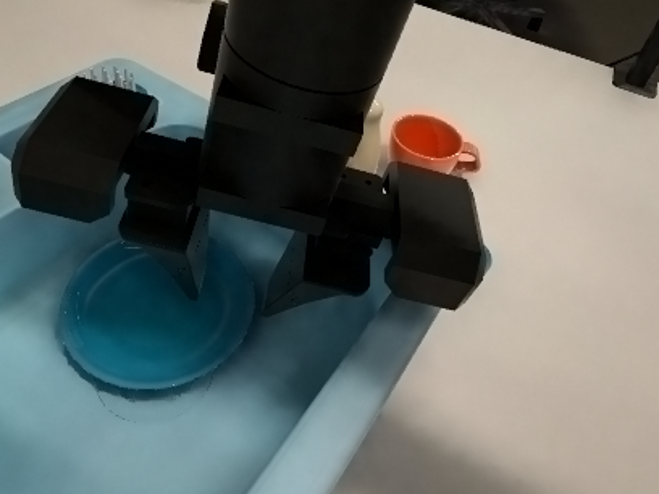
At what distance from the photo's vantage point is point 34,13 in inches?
21.66

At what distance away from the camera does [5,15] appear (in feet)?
1.772

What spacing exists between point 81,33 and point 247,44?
1.553 ft

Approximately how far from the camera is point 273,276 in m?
0.284

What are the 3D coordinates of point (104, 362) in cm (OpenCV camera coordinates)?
(-11.0, 5.5, 27.6)

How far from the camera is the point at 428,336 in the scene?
0.370 metres

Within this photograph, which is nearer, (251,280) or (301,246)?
(301,246)

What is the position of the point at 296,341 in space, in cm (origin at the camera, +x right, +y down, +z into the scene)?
(-1.8, 4.9, 30.7)

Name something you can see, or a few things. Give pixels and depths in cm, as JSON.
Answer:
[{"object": "orange mug", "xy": [438, 149], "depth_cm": 47.3}]

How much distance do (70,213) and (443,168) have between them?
0.297 meters

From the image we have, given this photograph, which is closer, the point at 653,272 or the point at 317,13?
the point at 317,13

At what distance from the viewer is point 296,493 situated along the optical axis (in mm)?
202

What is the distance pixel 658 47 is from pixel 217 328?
1.836 feet

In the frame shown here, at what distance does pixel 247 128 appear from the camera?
175 mm

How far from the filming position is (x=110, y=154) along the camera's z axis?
0.653 feet

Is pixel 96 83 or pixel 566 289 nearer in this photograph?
pixel 96 83

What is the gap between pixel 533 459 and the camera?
331 millimetres

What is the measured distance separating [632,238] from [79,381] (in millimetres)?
413
